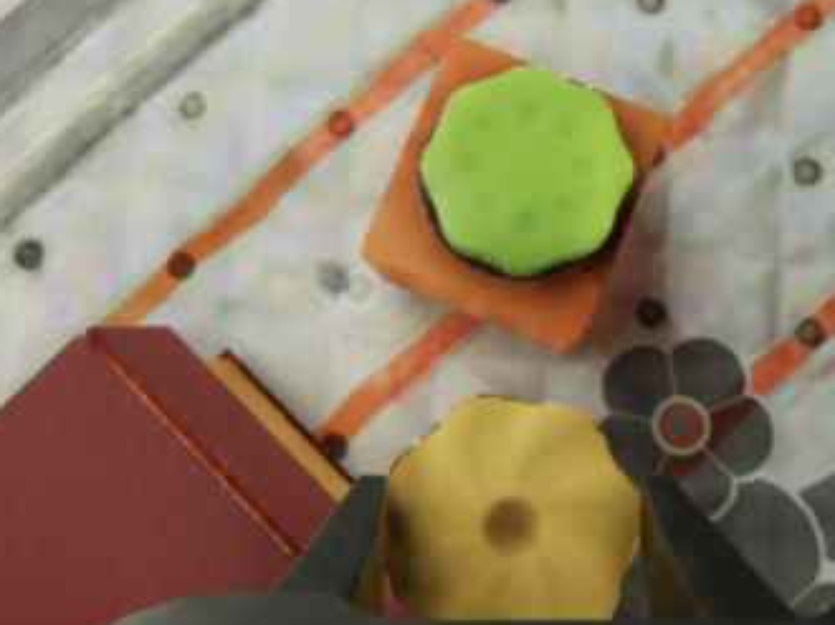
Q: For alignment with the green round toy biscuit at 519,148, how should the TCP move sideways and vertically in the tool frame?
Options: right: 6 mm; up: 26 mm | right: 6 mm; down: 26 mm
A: right: 6 mm; up: 26 mm
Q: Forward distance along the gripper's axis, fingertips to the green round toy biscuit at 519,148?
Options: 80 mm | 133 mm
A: 80 mm
